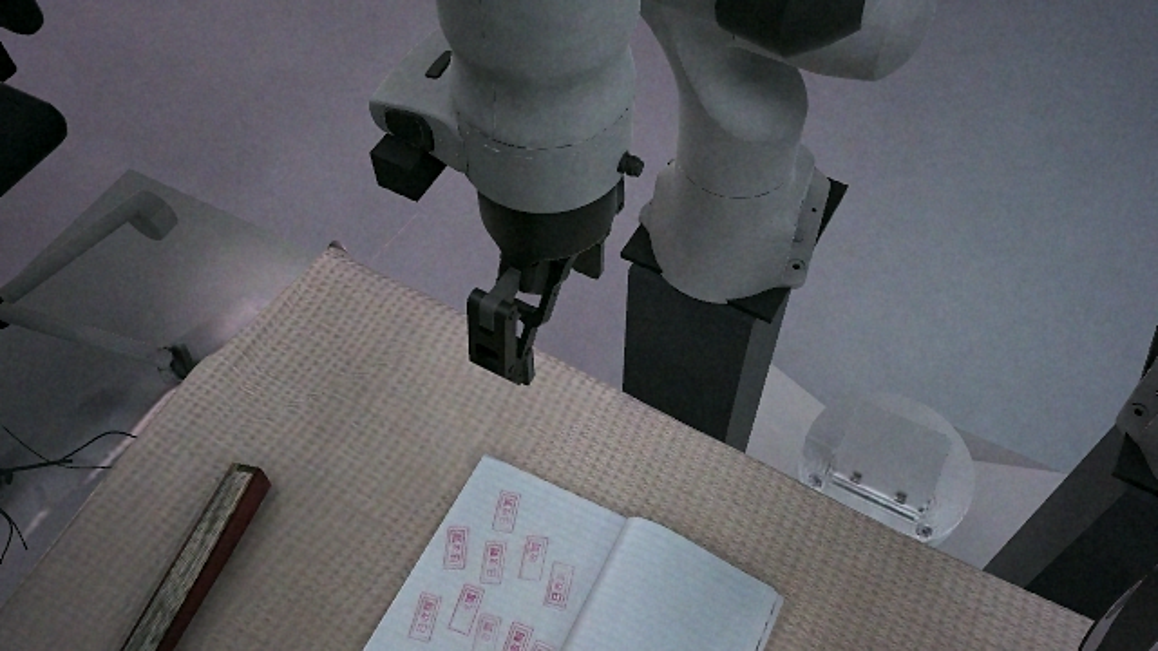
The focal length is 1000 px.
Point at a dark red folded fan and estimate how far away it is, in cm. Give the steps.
Position in the image: (185, 574)
Opposite edges: (179, 552), (218, 576)
Size in the image = √((218 − 179)² + (576 − 552)²) = 46 px
Actual size ≈ 3.8 cm
Depth = focal length × actual size / size in the image = 1000 × 3.8 / 46 = 82.6 cm
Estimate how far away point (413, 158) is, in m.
0.505
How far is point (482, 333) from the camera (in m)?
0.542
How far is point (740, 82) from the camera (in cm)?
81.9
